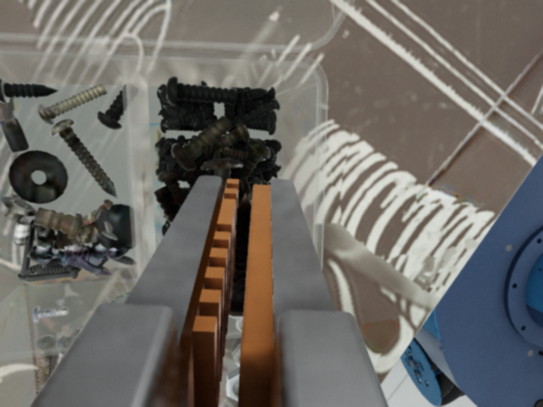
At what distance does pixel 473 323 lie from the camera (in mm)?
697

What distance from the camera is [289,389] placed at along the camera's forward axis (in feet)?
0.086

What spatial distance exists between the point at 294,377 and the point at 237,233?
0.043 m

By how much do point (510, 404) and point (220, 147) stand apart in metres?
0.884

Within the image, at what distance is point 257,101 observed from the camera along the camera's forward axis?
0.362ft

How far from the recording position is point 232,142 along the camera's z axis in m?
0.108

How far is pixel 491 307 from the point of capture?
2.292 feet

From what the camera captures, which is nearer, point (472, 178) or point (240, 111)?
point (240, 111)

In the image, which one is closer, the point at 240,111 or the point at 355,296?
the point at 240,111

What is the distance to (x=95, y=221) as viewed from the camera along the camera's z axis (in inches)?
4.38

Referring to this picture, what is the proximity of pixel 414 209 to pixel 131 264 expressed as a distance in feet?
0.313

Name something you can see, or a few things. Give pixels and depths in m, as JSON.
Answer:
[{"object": "dark screw", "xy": [81, 154], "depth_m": 0.109}, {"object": "dark screws", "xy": [248, 107], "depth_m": 0.109}]

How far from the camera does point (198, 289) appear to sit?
0.047 metres

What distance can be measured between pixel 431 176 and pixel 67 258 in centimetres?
11.8

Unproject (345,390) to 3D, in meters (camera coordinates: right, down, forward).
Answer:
(0.005, 0.012, 0.026)

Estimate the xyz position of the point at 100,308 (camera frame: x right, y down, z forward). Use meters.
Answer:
(-0.014, 0.008, 0.032)

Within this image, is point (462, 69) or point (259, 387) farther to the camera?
point (462, 69)

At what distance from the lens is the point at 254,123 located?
109 millimetres
